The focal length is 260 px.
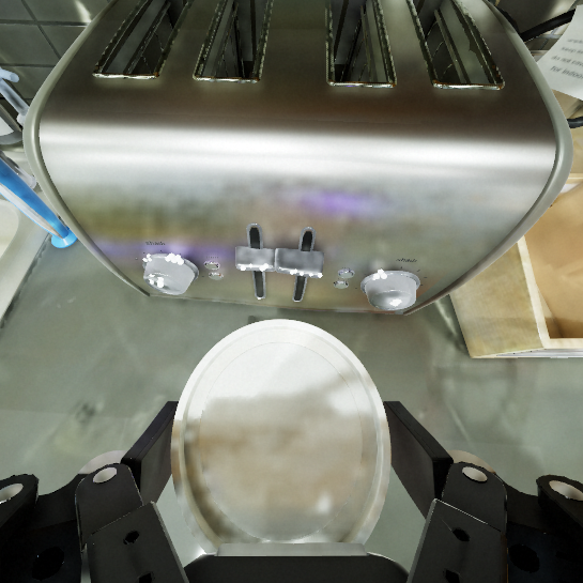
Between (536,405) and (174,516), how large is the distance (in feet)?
1.11

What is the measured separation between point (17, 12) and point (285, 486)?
50.9 centimetres

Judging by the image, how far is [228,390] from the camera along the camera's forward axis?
0.11m

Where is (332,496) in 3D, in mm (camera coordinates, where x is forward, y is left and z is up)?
(102, -12, -64)

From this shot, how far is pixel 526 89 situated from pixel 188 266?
0.745ft

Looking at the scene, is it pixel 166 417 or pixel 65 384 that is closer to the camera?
pixel 166 417

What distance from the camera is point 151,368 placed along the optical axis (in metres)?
0.28

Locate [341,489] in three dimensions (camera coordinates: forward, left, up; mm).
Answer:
(103, -15, -62)

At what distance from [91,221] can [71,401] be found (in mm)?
201

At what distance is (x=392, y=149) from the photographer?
123mm

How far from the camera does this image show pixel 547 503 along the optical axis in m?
0.08

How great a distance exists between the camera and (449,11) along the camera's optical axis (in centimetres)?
16.7

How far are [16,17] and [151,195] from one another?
368mm

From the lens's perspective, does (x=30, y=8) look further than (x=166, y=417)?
Yes

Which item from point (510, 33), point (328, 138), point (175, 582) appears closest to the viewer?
point (175, 582)

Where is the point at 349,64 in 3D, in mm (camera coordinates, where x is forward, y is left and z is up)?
(223, -55, 224)

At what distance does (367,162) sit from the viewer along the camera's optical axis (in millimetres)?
125

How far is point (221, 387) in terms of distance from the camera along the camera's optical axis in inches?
4.28

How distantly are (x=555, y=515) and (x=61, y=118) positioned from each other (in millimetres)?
233

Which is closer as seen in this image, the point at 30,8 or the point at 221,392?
the point at 221,392

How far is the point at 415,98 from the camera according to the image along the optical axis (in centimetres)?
12.4

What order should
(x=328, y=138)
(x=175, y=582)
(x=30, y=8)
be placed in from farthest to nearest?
(x=30, y=8) → (x=328, y=138) → (x=175, y=582)

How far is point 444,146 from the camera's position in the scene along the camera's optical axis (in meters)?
0.12
